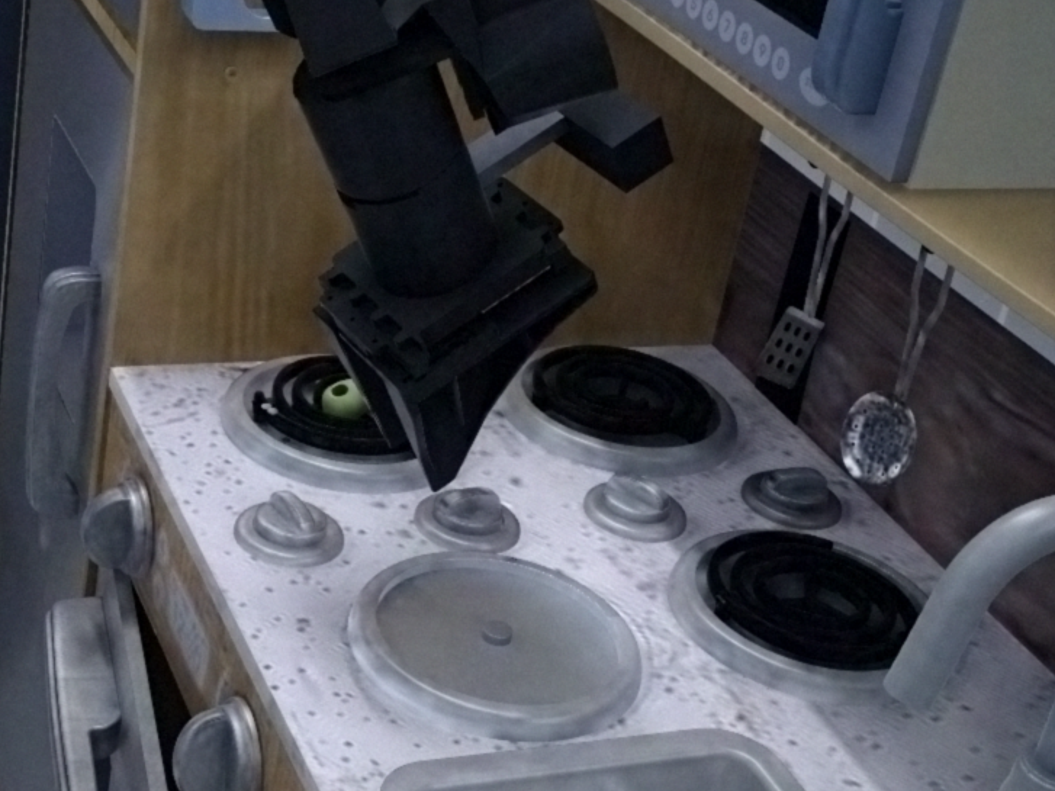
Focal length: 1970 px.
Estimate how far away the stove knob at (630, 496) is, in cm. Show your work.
True span ≈ 3.6 cm
Edge pixels: (603, 487), (670, 510)
Span in pixels = √((670 − 603)² + (510 − 487)²) = 71 px
Distance from the camera = focal length × true span ÷ span in pixels = 1970 × 3.6 ÷ 71 = 99.9 cm
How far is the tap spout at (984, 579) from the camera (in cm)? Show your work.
True span ≈ 8.9 cm
Edge pixels: (892, 696), (1052, 495)
Span in pixels = √((1052 − 892)² + (696 − 495)²) = 257 px
Distance from the camera = focal length × true span ÷ span in pixels = 1970 × 8.9 ÷ 257 = 68.2 cm
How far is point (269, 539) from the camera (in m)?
0.94
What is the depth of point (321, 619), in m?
0.90
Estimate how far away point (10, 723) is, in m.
1.40
